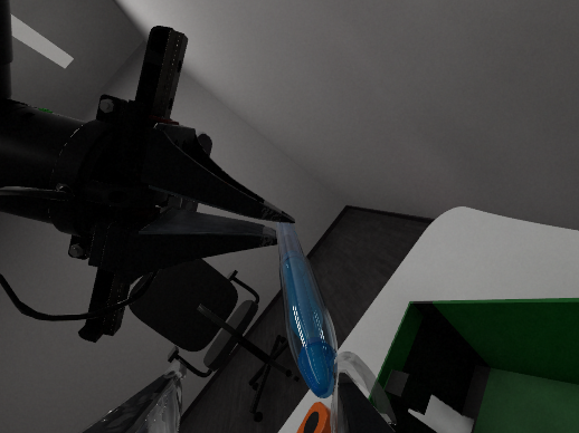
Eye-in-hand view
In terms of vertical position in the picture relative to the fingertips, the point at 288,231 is further up.
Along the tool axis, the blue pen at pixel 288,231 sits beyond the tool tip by 0.10 m.
